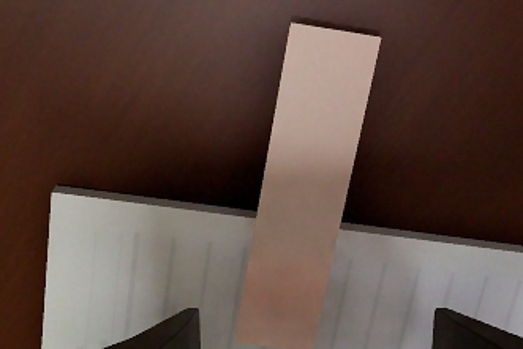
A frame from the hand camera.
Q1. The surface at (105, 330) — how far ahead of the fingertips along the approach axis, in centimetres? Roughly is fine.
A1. To be level with the surface at (105, 330), the gripper must still advance 1 centimetre.

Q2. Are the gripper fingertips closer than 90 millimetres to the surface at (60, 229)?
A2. Yes.

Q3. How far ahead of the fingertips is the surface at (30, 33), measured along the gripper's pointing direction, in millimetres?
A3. The forward offset of the surface at (30, 33) from the gripper's fingertips along the tool axis is 9 millimetres.

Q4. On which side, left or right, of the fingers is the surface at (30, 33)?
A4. Relative to the gripper, the surface at (30, 33) is on the left.

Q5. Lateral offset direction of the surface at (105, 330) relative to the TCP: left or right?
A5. In this image, the surface at (105, 330) sits on the gripper's left.

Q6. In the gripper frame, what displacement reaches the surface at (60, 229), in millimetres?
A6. The hand-frame displacement from the fingertips to the surface at (60, 229) is 56 millimetres to the left, 22 millimetres up and 7 millimetres forward.

